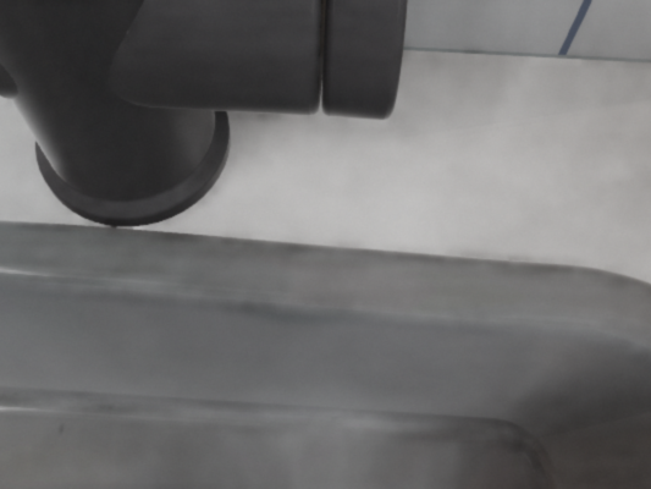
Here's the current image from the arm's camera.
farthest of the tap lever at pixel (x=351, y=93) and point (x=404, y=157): point (x=404, y=157)
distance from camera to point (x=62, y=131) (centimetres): 11
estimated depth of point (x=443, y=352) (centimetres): 14
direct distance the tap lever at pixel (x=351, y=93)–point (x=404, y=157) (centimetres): 4
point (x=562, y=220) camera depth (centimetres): 14
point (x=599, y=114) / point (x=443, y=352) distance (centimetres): 6
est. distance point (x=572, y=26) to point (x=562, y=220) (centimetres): 4
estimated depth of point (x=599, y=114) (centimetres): 15
